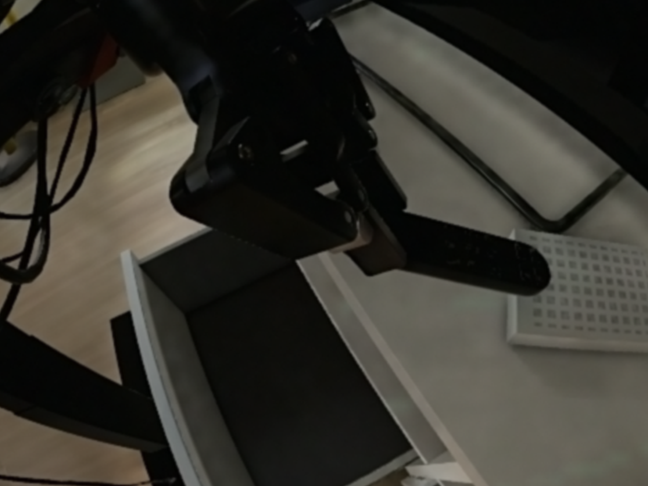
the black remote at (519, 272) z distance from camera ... 18.1 centimetres
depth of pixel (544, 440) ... 19.2 centimetres
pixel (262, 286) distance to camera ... 82.5 centimetres
